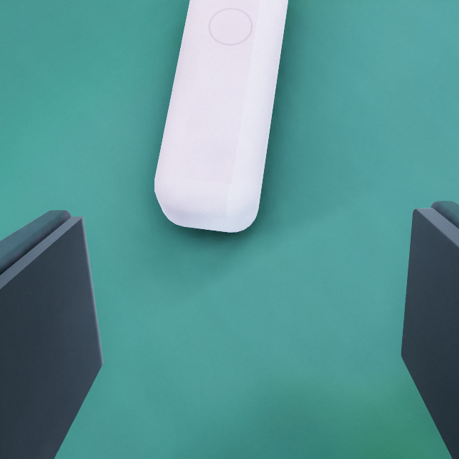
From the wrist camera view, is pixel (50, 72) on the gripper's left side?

yes

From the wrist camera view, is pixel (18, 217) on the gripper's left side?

yes

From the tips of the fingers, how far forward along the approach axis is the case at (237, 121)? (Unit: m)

about 0.069 m

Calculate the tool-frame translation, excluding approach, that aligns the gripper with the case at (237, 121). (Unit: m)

left 0.005 m, up 0.022 m

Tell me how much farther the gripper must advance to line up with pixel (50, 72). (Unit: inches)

about 4.3 in

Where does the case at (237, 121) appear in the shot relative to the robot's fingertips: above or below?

above

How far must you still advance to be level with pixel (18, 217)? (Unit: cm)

about 7.9 cm

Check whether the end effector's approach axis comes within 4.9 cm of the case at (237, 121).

yes

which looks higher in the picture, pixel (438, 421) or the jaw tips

the jaw tips

